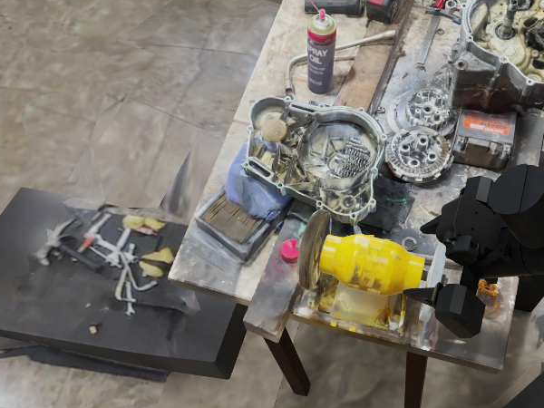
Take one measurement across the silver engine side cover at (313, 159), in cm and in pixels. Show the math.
True span ≈ 23.2 cm
Edges: (246, 149), (378, 169)
Span in the image = √((378 − 246)² + (169 − 149)²) = 134 px
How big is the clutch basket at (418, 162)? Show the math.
True span ≈ 11.6 cm
Edges: (386, 149), (448, 159)
Span in the image = √((448 − 386)² + (159 − 149)²) = 63 px
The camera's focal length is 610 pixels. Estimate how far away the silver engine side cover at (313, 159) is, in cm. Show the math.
Distance from the camera = focal length × true span ÷ span in the image = 610 × 23.2 ÷ 134 = 105.6 cm
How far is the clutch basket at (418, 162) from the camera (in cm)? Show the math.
Distance from the camera = focal length × true span ÷ span in the image = 610 × 11.6 ÷ 63 = 112.3 cm
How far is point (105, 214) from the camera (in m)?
2.467
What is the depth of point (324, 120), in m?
1.072
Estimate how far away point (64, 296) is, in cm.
231.5
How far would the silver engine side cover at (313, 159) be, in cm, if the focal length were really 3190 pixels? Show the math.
Distance from the camera = focal length × true span ÷ span in the image = 3190 × 23.2 ÷ 134 = 552.3 cm
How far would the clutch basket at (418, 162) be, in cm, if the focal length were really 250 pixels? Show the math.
Distance from the camera = focal length × true span ÷ span in the image = 250 × 11.6 ÷ 63 = 46.0 cm
